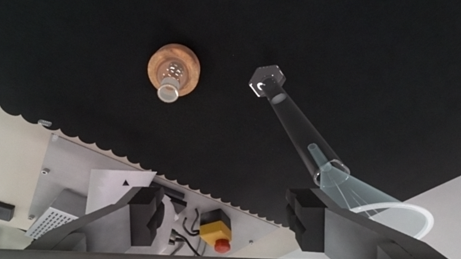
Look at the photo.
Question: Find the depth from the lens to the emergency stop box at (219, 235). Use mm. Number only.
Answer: 472

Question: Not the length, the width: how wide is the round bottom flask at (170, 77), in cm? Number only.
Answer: 4.3

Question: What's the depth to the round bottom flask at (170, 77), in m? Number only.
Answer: 0.229

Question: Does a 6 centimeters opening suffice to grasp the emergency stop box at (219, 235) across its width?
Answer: No.

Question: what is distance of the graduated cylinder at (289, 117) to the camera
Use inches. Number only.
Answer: 7.7

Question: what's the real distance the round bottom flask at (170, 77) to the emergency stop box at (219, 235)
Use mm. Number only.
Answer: 462

